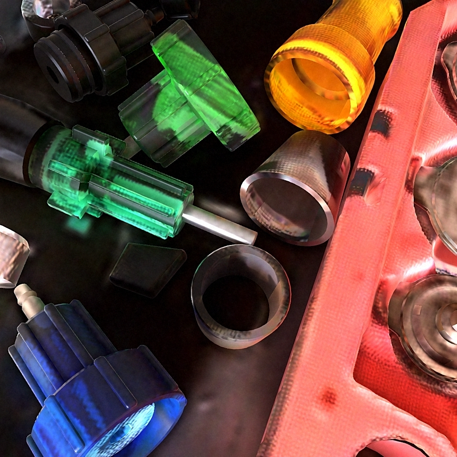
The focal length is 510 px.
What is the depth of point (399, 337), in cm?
19.6
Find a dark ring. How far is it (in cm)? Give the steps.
Position in the image: (271, 284)
Endpoints: (229, 245), (253, 344)
Apparent size = sqrt((253 - 229)**2 + (344 - 245)**2) = 102 px
Actual size ~ 4.1 cm
Distance = focal length * actual size / apparent size = 510 * 4.1 / 102 = 20.5 cm
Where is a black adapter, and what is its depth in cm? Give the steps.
Position in the image: (89, 64)
Endpoints: (94, 10), (110, 95)
Apparent size = sqrt((110 - 94)**2 + (95 - 10)**2) = 86 px
Actual size ~ 4.0 cm
Distance = focal length * actual size / apparent size = 510 * 4.0 / 86 = 23.7 cm
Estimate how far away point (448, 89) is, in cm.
25.0
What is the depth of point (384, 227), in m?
0.194
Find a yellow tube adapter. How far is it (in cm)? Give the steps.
Position in the image: (349, 35)
Endpoints: (289, 37), (374, 74)
Apparent size = sqrt((374 - 289)**2 + (74 - 37)**2) = 93 px
Actual size ~ 4.4 cm
Distance = focal length * actual size / apparent size = 510 * 4.4 / 93 = 24.1 cm
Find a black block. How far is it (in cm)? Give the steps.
Position in the image: (134, 266)
Endpoints: (119, 257), (172, 276)
Apparent size = sqrt((172 - 119)**2 + (276 - 257)**2) = 56 px
Actual size ~ 2.5 cm
Distance = focal length * actual size / apparent size = 510 * 2.5 / 56 = 22.8 cm
